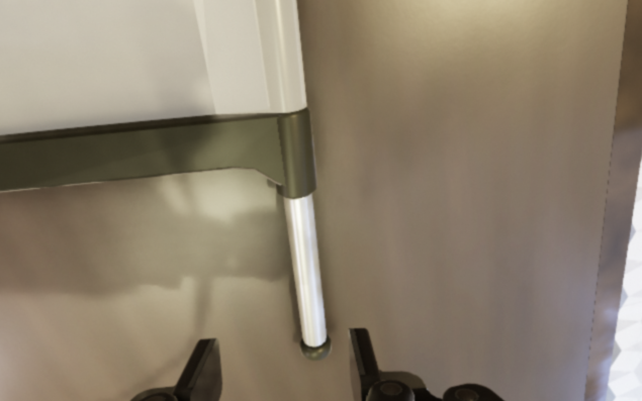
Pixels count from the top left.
[request] What distance separates the point at (150, 269) from the camera? Report lengths in centimetres. Leave out the unit.
[reply] 22.3
[request] How much is the distance from the point at (623, 131) to the point at (604, 88)? Report lengths in centimetres. Leave out the unit.
[reply] 2.7
[request] What's the depth of the point at (604, 88) in this frame? Report lengths in centimetres. Leave out the unit.
[reply] 19.3
[request] What's the distance from my viewpoint to the point at (623, 131)? Report lengths in centimetres. Leave out the unit.
[reply] 20.3
[request] Length of the straight line joining the point at (579, 194) and the point at (604, 216)? Report lengths in centimetres. Leave out the unit.
[reply] 2.3
[request] Compare the point at (604, 216) with the point at (485, 84): which one is closer to the camera?
[reply] point at (485, 84)
[request] how far between the point at (150, 269) and the point at (485, 84)
Report lengths in centimetres. Leave out the unit.
[reply] 19.1
